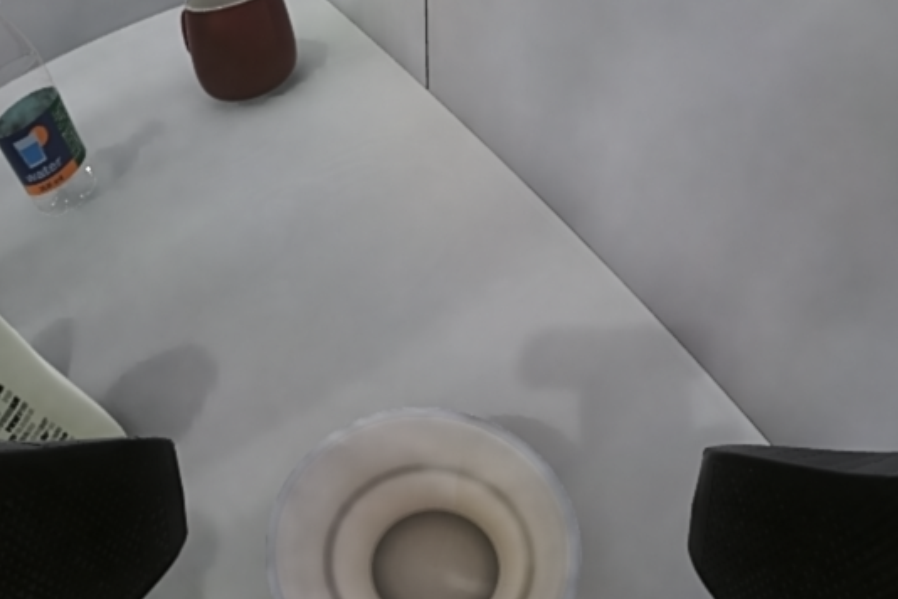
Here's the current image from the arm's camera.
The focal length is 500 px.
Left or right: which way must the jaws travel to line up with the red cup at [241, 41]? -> left
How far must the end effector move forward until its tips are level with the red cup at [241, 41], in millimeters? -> 233
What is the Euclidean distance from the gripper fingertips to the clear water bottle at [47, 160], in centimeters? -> 34.7
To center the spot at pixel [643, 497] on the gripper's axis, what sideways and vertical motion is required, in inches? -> right by 3.2, down by 2.0
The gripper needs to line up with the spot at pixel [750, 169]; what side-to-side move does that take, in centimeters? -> right by 11.2
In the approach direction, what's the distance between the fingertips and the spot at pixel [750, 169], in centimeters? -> 8.2
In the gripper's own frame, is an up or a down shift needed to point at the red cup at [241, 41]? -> up
